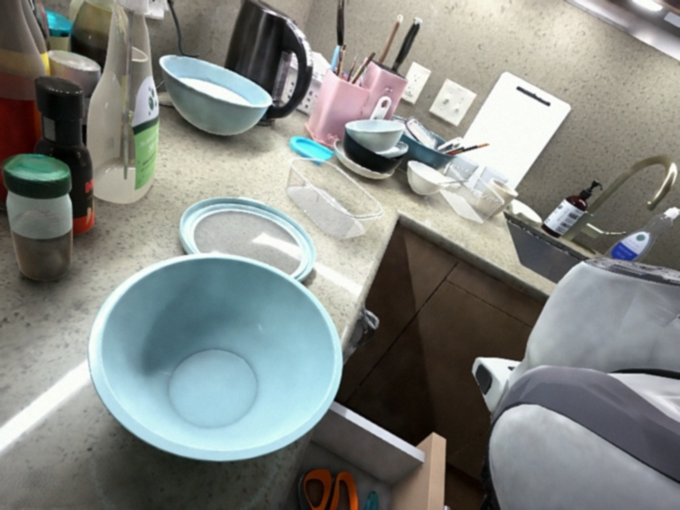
The extra depth of the light blue bowl seen at <213, 118> over the spray bottle seen at <122, 87> is 276 mm.
The front-to-back separation from pixel <635, 468> back to pixel <119, 327> is 130 mm.
Judging by eye, pixel <311, 257> is 507 mm from the camera.
